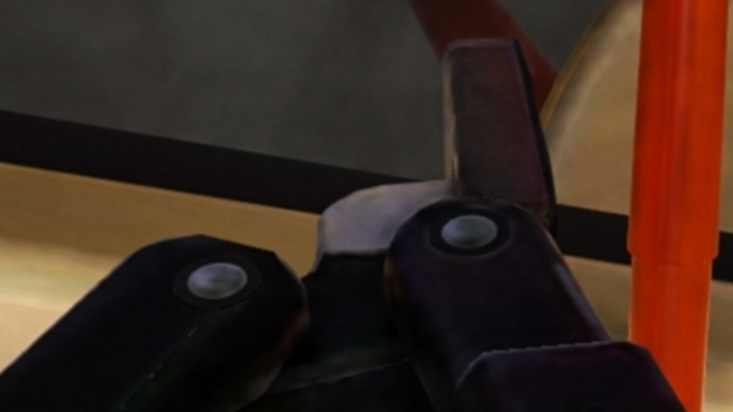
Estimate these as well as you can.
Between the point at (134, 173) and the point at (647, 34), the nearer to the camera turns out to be the point at (647, 34).
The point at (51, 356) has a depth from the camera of 108 millimeters.
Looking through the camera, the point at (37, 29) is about 1184 millimeters away.
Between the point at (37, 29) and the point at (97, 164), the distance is 911 millimeters.
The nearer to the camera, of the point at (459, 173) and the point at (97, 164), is the point at (459, 173).
